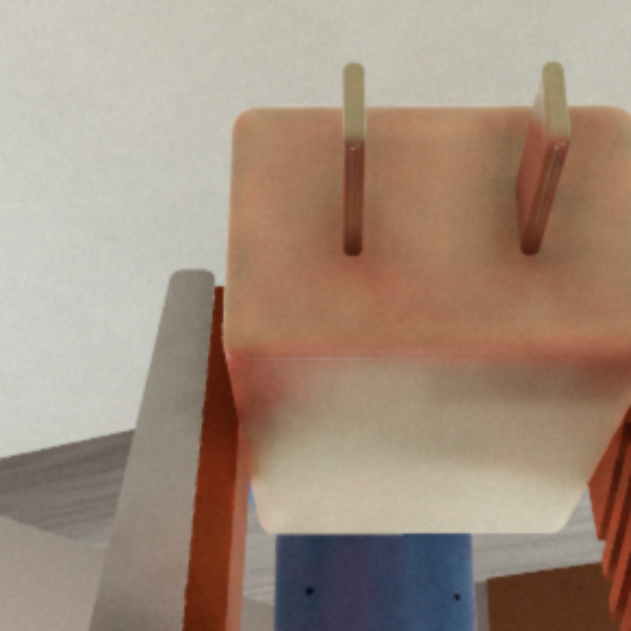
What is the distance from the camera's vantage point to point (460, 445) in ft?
0.35

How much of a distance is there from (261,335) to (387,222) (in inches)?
0.49

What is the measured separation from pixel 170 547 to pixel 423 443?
2.3cm

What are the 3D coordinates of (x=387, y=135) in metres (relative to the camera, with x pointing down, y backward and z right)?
(-0.013, -0.097, 0.005)

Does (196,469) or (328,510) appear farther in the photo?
(328,510)

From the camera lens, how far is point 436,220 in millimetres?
94

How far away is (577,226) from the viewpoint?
0.09 meters

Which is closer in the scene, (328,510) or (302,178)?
(302,178)

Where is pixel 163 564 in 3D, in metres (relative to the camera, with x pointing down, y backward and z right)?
(0.018, -0.097, -0.011)

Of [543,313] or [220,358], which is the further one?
[220,358]

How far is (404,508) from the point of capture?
0.12 m

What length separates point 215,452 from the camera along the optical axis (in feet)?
0.34

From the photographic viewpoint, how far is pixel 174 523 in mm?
99

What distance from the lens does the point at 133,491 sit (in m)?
0.10

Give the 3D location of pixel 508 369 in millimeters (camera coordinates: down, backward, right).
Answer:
(4, -93, 14)

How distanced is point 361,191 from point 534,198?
1.2 cm

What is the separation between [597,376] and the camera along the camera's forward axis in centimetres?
9.4

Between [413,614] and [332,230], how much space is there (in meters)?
0.55

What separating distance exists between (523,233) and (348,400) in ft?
0.06

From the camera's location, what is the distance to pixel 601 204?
0.09 metres
